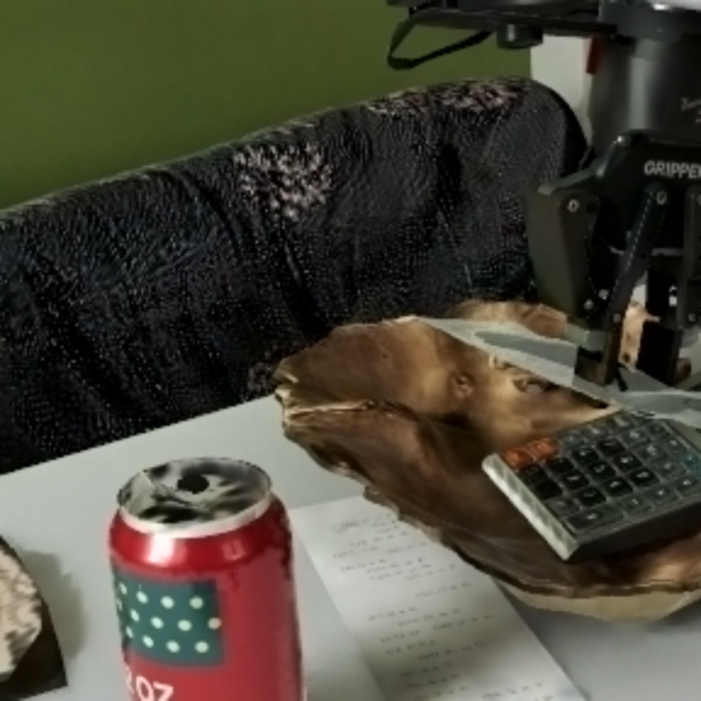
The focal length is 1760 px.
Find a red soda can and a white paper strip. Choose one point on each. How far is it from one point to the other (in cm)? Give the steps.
Red soda can: at (237, 636), depth ~ 62.1 cm
White paper strip: at (446, 638), depth ~ 76.5 cm
Offset across the image ~ 7.1 cm
Depth offset = 76.5 - 62.1 = 14.4 cm
Distance = sqrt(offset across the image**2 + depth offset**2) = sqrt(7.1**2 + 14.4**2) = 16.1 cm
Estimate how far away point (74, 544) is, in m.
0.856
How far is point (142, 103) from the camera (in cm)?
153.2
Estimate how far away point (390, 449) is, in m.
0.848
